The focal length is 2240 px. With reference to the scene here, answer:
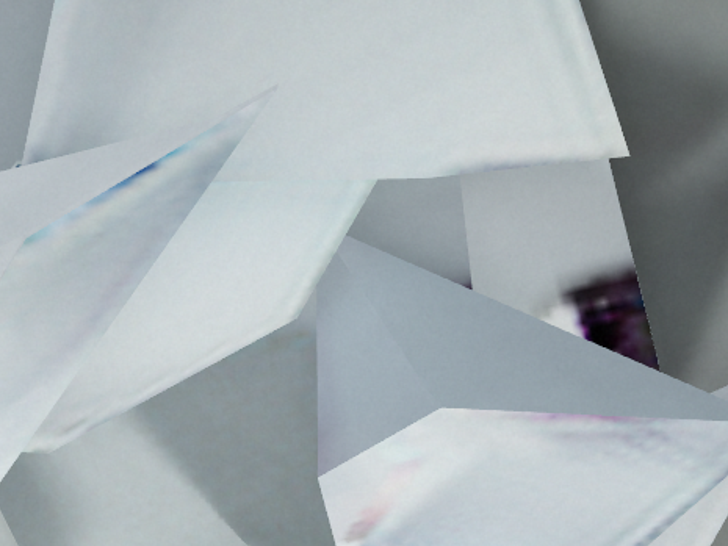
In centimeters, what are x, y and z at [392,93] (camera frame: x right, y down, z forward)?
(0.2, -1.4, 17.7)

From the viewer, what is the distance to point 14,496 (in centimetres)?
21.9

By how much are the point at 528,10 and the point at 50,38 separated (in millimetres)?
41

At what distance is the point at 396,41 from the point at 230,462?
0.059m

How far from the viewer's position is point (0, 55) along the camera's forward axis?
7.26 inches

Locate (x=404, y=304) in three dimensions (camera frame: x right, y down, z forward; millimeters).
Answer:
(3, 3, 193)

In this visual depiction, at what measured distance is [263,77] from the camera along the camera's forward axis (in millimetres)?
169

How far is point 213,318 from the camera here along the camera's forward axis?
18.7 centimetres

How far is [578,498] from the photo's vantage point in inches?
7.81

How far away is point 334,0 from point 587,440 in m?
0.047

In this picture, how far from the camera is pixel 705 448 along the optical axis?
0.647 feet

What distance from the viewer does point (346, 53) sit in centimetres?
17.2

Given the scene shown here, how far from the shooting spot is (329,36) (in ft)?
0.559

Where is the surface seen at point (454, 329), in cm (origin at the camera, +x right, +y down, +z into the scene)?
(0.8, 0.5, 19.2)

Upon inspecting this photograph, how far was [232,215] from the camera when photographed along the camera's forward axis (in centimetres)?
18.1

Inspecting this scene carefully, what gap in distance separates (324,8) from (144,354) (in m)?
0.035
